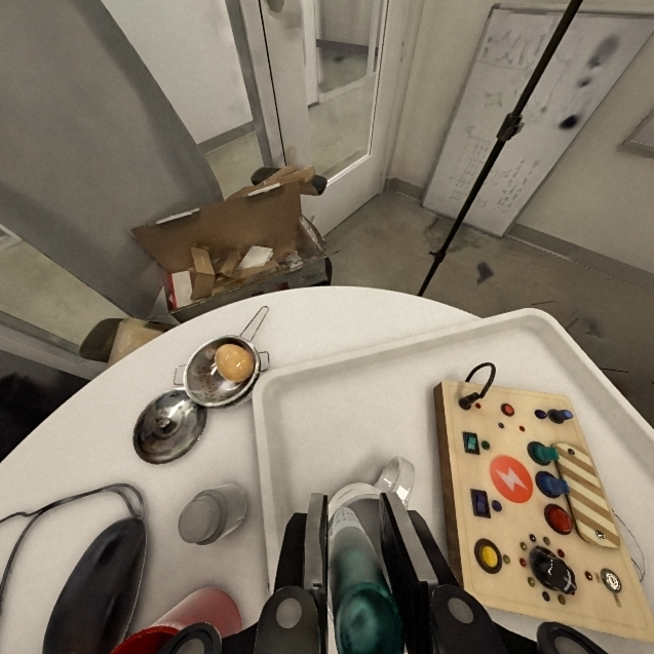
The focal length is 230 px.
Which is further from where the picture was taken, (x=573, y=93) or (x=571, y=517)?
(x=573, y=93)

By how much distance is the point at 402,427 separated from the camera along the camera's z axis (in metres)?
0.299

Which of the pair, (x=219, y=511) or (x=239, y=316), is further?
(x=239, y=316)

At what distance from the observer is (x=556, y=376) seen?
1.073 ft

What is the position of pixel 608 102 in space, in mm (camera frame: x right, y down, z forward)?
(1187, -957, 953)

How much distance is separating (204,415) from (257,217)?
0.545m

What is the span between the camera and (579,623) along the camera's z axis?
0.642 feet

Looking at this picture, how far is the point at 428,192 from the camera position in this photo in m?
1.624

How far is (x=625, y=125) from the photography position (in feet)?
3.170

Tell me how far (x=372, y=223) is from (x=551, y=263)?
114.0 centimetres

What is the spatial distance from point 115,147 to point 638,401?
201.4cm

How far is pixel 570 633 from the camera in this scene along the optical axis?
0.156 ft

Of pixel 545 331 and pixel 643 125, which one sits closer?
pixel 545 331

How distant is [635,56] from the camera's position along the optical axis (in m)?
0.830

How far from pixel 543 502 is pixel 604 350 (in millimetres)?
1435

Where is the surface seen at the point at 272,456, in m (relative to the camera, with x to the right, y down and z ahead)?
(-0.064, 0.148, 0.268)

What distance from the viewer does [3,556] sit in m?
0.250

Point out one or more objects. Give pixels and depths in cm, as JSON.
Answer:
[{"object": "small bottle", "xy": [218, 512], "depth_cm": 21.6}]
